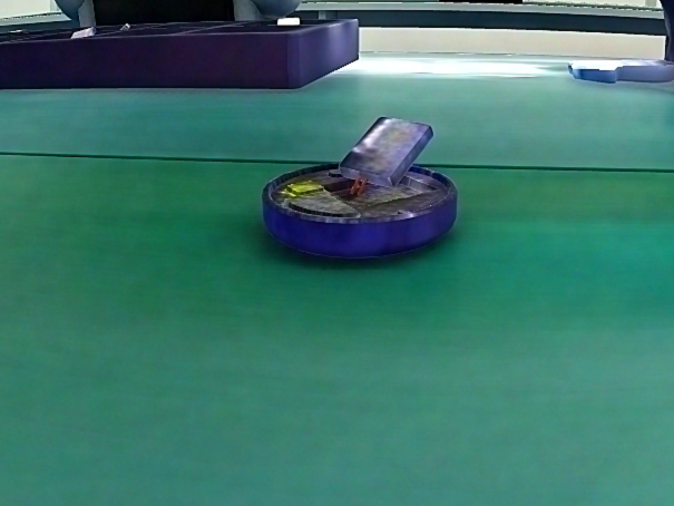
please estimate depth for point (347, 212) Roughly 12.6 cm from the viewpoint.
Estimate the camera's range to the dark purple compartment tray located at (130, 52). It's about 33.5 cm away.
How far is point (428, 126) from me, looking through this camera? The camera is 14.3 cm from point (428, 126).
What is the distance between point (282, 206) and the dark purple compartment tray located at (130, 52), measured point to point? Close to 24.9 cm.
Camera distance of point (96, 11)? Point (96, 11) sits about 61.9 cm away.
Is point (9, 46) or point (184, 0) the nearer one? That's point (9, 46).
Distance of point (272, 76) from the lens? Around 32.0 cm.
